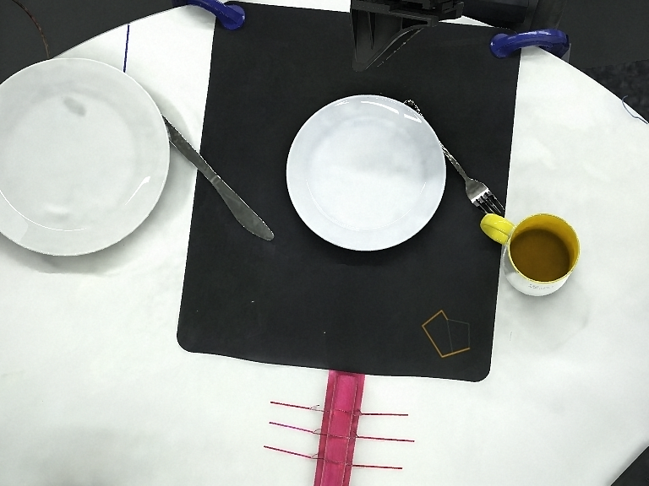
is the silver fork near (474,189) closer than 1 m to the camera
Return JSON.

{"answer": false}

What's the depth of the blue clamp near (551,41) in this frame? I need it in m. Return JSON.

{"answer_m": 2.3}

How far is point (406,307) from me, looking through this camera? I need it in m. Return JSON.

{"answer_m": 2.2}

How much is the distance from point (568,146) to the large white plate near (94,192)? I need it in m. Return JSON.

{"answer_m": 0.6}

What depth would a depth sensor at the camera report for the pink holder near (329,462)? I need it in m. Return JSON.

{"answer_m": 2.2}

distance camera point (39,188)
I need it in m. Return JSON.

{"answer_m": 2.3}

At what distance from the camera does point (568,146) appear? I need it in m. Return JSON.

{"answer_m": 2.3}

